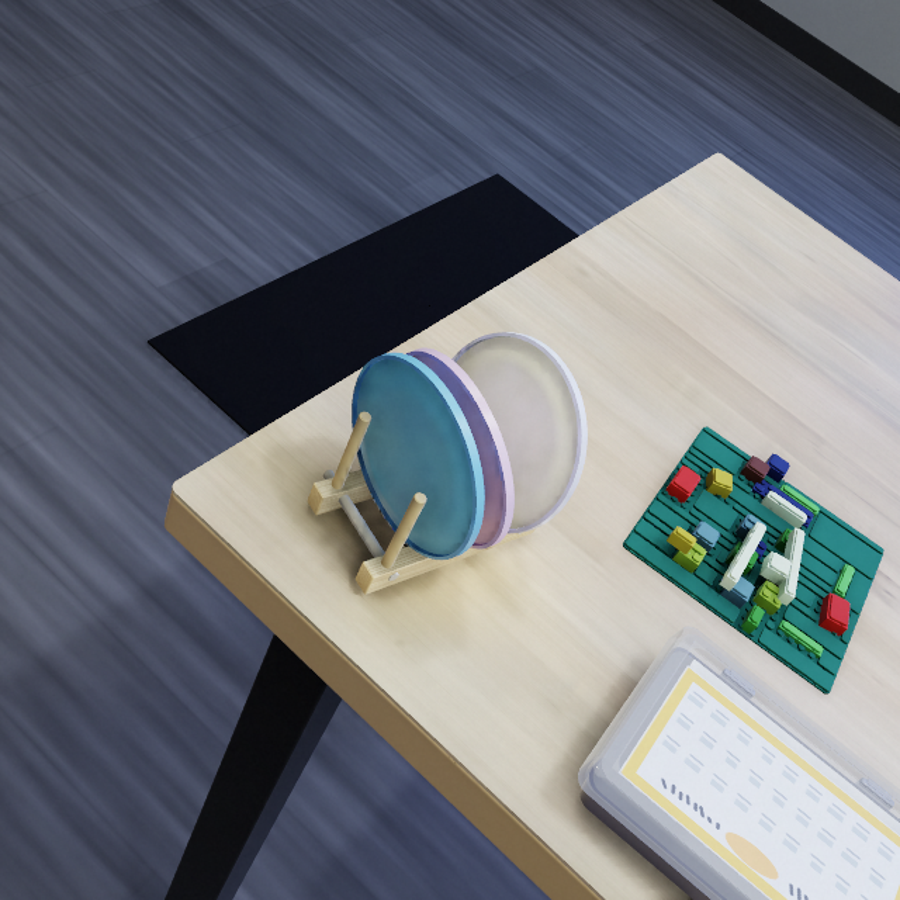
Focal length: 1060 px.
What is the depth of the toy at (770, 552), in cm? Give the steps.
Actual size ~ 16.1 cm
Opposite edges: (667, 477), (858, 616)
Size in pixels = sqrt((858 - 667)**2 + (616 - 477)**2) = 236 px
Depth = focal length * actual size / size in pixels = 1060 * 16.1 / 236 = 72.3 cm
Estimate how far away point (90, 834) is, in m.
1.334
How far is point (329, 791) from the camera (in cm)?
147.5
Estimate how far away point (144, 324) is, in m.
1.931
